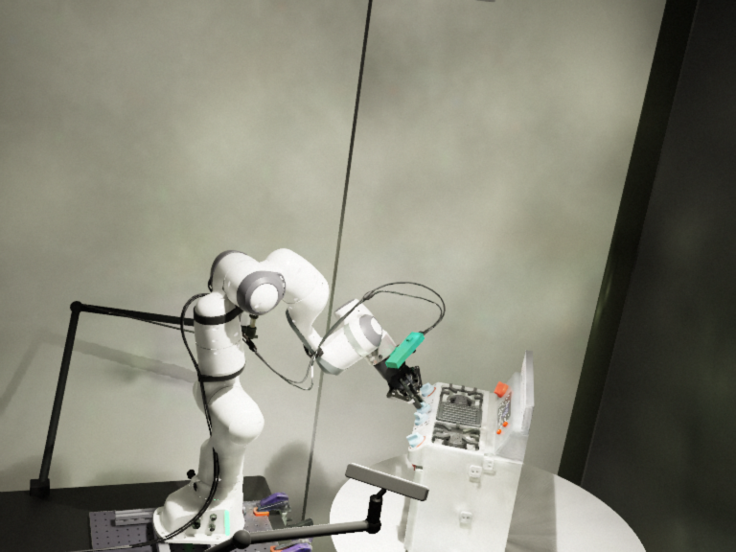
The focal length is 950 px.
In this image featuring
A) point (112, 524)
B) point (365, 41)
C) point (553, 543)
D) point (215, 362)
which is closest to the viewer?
point (215, 362)

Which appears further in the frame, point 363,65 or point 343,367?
point 363,65

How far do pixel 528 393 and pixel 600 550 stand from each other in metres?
0.625

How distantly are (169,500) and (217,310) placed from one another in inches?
21.82

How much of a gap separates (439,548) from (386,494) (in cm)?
37.2

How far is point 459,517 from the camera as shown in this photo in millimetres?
2444

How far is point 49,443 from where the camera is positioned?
8.487 feet

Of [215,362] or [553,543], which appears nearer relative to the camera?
[215,362]

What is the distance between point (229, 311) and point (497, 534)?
920 mm

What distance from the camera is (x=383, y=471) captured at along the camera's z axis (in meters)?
2.946

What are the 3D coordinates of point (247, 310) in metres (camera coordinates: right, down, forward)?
(-0.272, 0.077, 2.137)

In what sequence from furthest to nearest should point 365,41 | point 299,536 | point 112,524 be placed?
point 365,41, point 112,524, point 299,536

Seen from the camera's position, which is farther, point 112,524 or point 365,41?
point 365,41

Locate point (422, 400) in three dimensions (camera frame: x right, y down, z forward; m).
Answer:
(0.149, 0.340, 2.596)

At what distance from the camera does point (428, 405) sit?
8.519ft

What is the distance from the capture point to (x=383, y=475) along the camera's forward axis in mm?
1948

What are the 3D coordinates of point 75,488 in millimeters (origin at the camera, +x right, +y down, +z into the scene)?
(-797, 578, 2575)

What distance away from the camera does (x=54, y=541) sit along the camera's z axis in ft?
7.698

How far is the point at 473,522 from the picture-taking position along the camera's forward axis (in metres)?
2.444

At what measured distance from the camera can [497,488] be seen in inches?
94.67

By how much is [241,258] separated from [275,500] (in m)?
0.754

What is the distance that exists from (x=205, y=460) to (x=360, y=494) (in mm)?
644

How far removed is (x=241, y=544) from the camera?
6.024 feet
